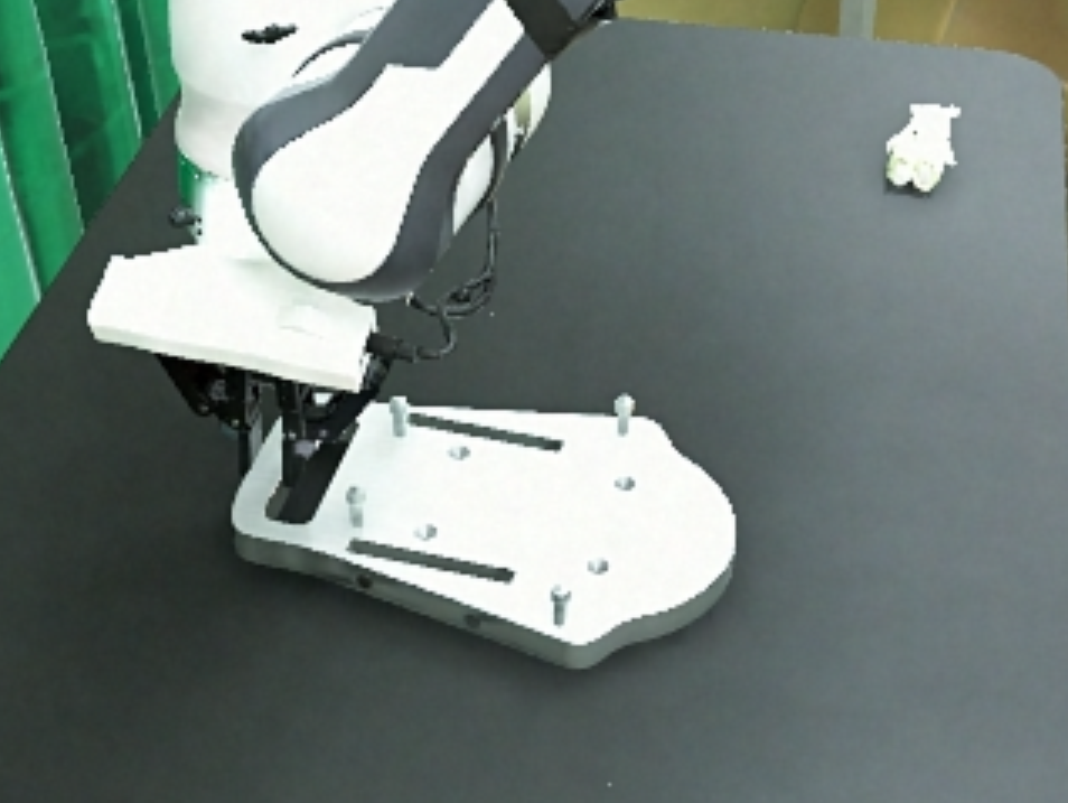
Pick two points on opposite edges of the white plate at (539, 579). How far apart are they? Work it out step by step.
Physical span ≈ 28.0 cm
Edge pixels: (231, 532), (734, 532)
Span in the image = 734 - 231 = 503 px
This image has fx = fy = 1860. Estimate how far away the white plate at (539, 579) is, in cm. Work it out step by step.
Depth = focal length · physical span / span in the image = 1860 · 28.0 / 503 = 103.5 cm
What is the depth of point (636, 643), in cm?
101.2
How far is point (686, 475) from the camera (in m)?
1.080
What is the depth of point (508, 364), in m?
1.193
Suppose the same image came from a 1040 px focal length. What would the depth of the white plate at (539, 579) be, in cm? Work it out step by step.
Depth = focal length · physical span / span in the image = 1040 · 28.0 / 503 = 57.9 cm
